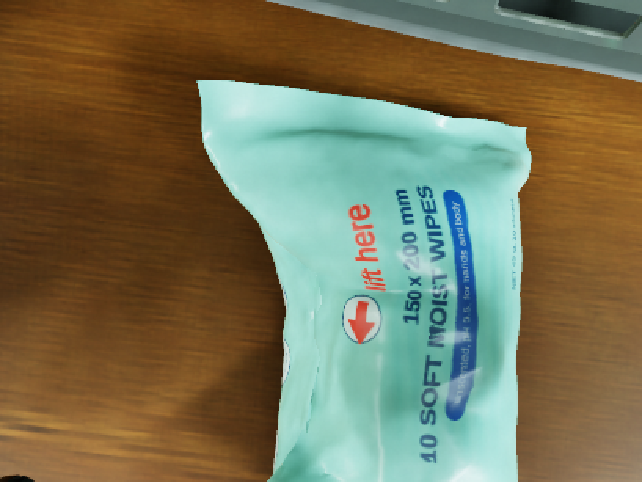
<question>depth of the mint green packet at (377, 354)</question>
<answer>13.8 cm</answer>
<question>How much more depth does pixel (2, 0) have than pixel (341, 437)?</question>
<answer>6.1 cm</answer>
<question>Checking: how far is pixel (302, 85) from the mint green packet at (377, 354)?</question>
<answer>8.6 cm</answer>
<question>Which would the camera see as farther away: pixel (302, 85) or pixel (314, 341)?</question>
<answer>pixel (302, 85)</answer>
<question>Not the pixel distance, the real one: how far is pixel (182, 220) from pixel (631, 407)?</question>
<answer>13.0 cm</answer>
<question>Please report the distance between the lens and pixel (182, 220).</question>
<answer>18.9 cm</answer>
<question>Give the depth of pixel (598, 388) relative to the camera.</question>
<answer>17.0 cm</answer>
<question>please estimate depth for pixel (631, 407)</question>
<answer>16.8 cm</answer>
